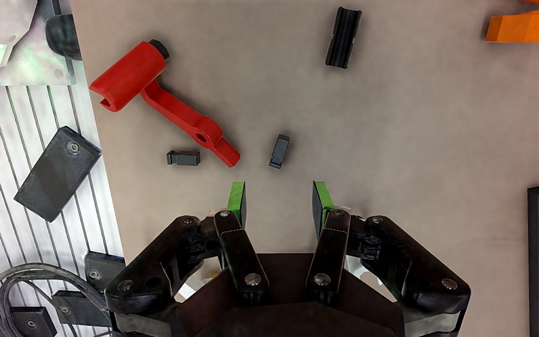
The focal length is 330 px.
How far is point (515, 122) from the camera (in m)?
0.261
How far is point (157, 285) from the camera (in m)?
0.129
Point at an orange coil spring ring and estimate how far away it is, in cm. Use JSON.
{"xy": [512, 23], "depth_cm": 21.0}
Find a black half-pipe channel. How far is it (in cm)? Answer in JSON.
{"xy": [337, 46], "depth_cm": 25.2}
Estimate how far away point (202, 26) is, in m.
0.261
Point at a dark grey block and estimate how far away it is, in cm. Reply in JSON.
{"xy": [282, 149], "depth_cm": 27.8}
